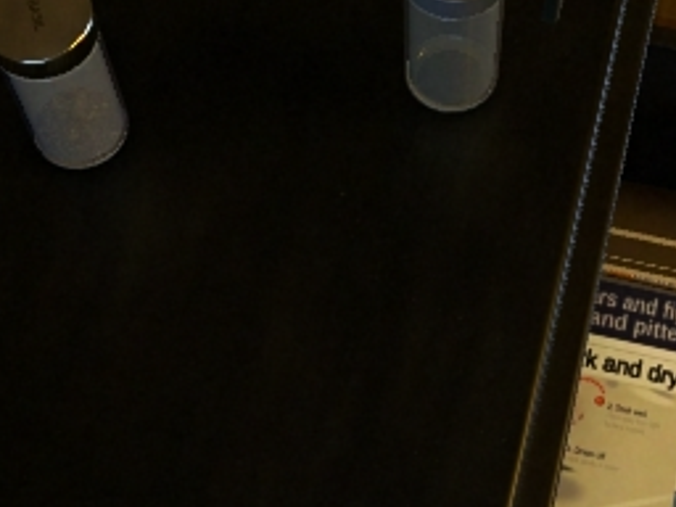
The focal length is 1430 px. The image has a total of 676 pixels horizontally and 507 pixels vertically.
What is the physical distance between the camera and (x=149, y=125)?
0.665 meters

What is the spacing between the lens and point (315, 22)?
0.687 m

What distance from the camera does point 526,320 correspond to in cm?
61.2

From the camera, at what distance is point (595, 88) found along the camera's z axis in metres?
0.663

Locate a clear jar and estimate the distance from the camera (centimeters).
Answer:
(450, 85), 63.4 centimeters

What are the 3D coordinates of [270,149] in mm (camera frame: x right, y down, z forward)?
(-30, -48, 656)

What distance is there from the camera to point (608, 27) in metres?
0.678

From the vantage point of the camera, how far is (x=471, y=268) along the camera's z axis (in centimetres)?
62.4

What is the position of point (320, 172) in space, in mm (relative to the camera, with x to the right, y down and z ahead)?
(-8, -37, 650)

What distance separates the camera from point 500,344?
0.608 m

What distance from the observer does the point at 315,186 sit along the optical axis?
0.647 meters
